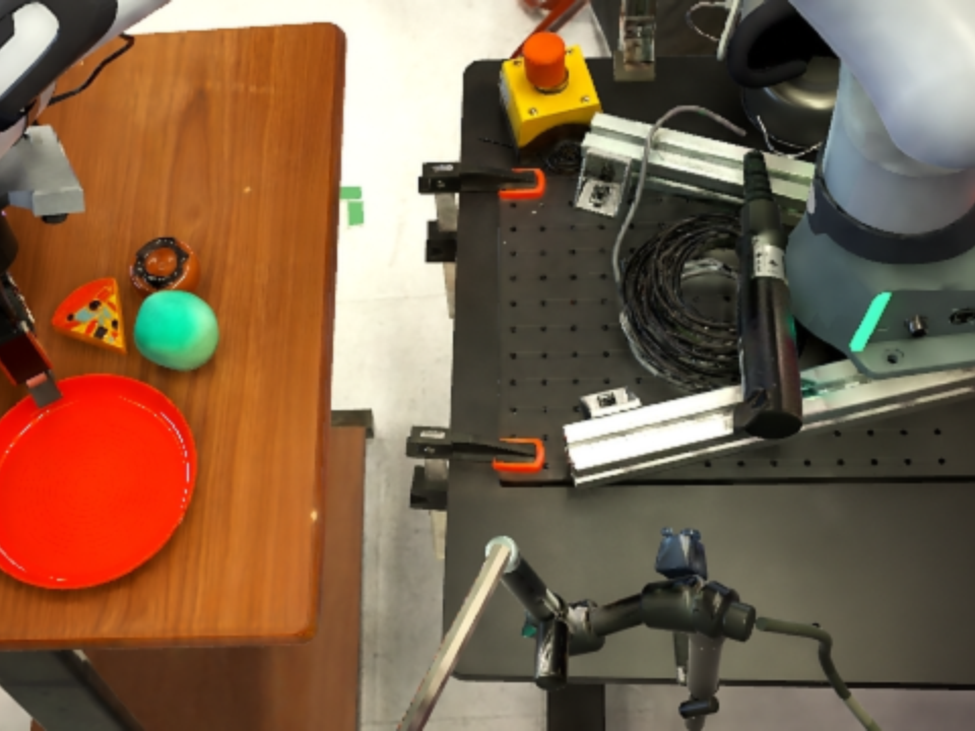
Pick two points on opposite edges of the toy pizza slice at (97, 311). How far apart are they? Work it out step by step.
Real size ≈ 5.9 cm
Opposite edges: (87, 342), (108, 278)
Apparent size = √((108 − 87)² + (342 − 278)²) = 67 px
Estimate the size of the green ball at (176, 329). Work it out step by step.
Real size ≈ 6.8 cm
Opposite edges: (136, 319), (219, 340)
Apparent size = √((219 − 136)² + (340 − 319)²) = 86 px
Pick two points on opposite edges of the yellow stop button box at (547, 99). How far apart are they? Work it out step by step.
Real size ≈ 10.0 cm
Opposite edges: (527, 38), (562, 142)
Apparent size = √((562 − 527)² + (142 − 38)²) = 110 px
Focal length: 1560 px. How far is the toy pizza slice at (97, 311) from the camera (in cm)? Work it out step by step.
Depth = focal length × real size ÷ apparent size = 1560 × 5.9 ÷ 67 = 137.4 cm
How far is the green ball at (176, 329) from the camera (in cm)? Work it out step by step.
Depth = focal length × real size ÷ apparent size = 1560 × 6.8 ÷ 86 = 123.3 cm
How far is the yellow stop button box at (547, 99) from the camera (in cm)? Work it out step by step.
Depth = focal length × real size ÷ apparent size = 1560 × 10.0 ÷ 110 = 141.8 cm
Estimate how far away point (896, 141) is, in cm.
91.2
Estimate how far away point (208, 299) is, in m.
1.311
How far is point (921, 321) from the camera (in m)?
1.159
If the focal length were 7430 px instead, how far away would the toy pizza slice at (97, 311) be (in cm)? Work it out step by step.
Depth = focal length × real size ÷ apparent size = 7430 × 5.9 ÷ 67 = 654.3 cm
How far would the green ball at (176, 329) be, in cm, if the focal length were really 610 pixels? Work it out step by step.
Depth = focal length × real size ÷ apparent size = 610 × 6.8 ÷ 86 = 48.2 cm
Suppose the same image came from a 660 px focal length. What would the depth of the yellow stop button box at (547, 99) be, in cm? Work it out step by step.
Depth = focal length × real size ÷ apparent size = 660 × 10.0 ÷ 110 = 60.0 cm
